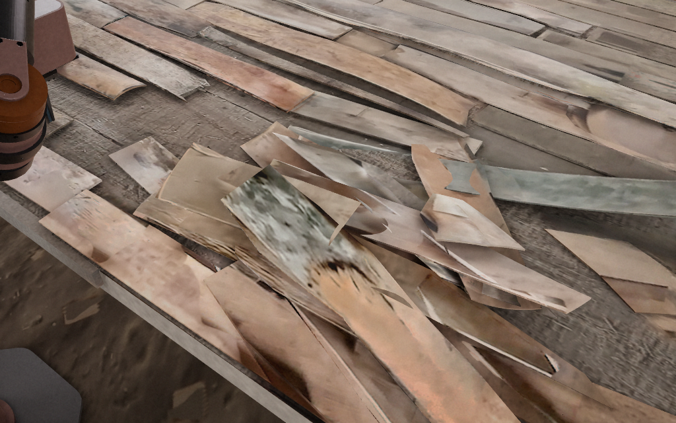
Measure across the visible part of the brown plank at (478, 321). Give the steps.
Physical span ≈ 4.2 cm
Opposite edges: (468, 337), (488, 308)
Span in the image = √((488 − 468)² + (337 − 308)²) = 35 px
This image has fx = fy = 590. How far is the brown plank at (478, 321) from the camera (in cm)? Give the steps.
Depth = focal length × physical span ÷ span in the image = 590 × 4.2 ÷ 35 = 70.8 cm
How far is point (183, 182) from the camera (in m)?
0.787
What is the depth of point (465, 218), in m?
0.768
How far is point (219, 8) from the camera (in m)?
1.320
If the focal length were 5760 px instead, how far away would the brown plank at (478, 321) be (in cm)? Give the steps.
Depth = focal length × physical span ÷ span in the image = 5760 × 4.2 ÷ 35 = 691.2 cm
